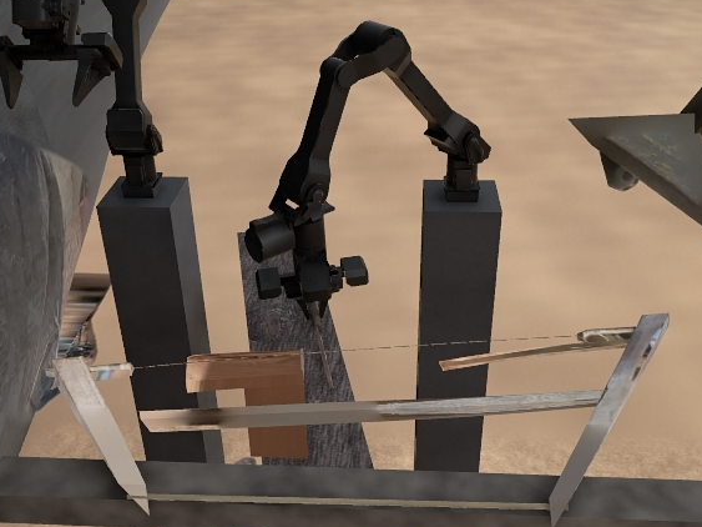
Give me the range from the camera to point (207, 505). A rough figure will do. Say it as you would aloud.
three feet
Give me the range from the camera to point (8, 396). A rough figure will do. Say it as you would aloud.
six feet
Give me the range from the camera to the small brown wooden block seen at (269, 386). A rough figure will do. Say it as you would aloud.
three feet
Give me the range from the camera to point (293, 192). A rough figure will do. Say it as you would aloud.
four feet
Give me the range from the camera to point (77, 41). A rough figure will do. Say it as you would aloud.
seven feet
